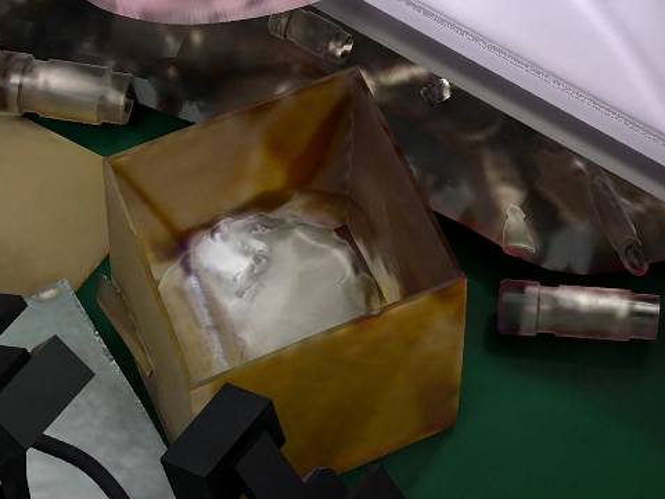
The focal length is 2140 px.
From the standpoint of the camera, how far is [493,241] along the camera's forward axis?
1.204 m

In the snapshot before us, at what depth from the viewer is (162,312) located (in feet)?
3.338

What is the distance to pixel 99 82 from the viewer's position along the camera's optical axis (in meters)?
1.253

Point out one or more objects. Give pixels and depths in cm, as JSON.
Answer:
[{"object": "pipe fitting", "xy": [105, 90], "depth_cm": 125.3}]

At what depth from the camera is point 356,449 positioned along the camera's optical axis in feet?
3.690

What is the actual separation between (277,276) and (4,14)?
0.272 meters

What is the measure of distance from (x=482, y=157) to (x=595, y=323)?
12.1 centimetres

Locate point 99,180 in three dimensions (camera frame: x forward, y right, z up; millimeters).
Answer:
(1248, -136, 40)

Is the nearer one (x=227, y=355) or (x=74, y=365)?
(x=74, y=365)

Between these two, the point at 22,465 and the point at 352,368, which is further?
the point at 352,368

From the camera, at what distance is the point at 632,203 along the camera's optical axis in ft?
3.917

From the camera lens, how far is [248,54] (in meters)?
1.274

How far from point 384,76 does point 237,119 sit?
0.198 metres

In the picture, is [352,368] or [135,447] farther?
[135,447]

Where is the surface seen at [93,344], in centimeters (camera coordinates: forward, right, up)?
(116.8, -13.1, -5.2)

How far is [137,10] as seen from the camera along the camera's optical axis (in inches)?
28.66

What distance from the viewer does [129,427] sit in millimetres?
1138

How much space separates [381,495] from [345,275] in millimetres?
283
